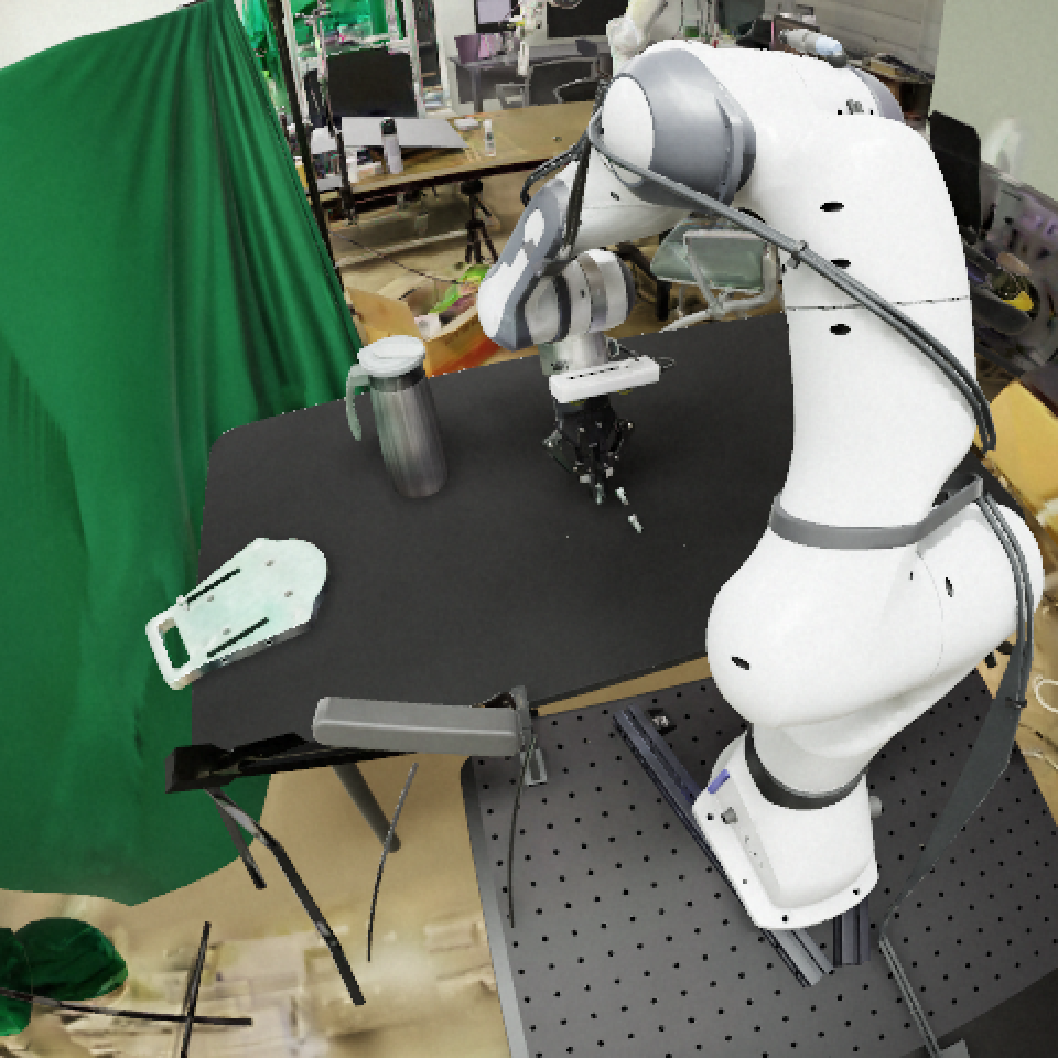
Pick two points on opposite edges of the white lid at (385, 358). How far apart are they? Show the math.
Real size ≈ 8.5 cm
Endpoints: (361, 366), (422, 346)
Apparent size = √((422 − 361)² + (366 − 346)²) = 64 px
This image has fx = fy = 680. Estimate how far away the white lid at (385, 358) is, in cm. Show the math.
Depth = focal length × real size ÷ apparent size = 680 × 8.5 ÷ 64 = 90.3 cm
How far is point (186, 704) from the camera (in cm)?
108.9
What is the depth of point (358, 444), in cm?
110.5
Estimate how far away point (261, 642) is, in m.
0.825
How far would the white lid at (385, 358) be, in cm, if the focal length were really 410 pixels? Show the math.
Depth = focal length × real size ÷ apparent size = 410 × 8.5 ÷ 64 = 54.5 cm
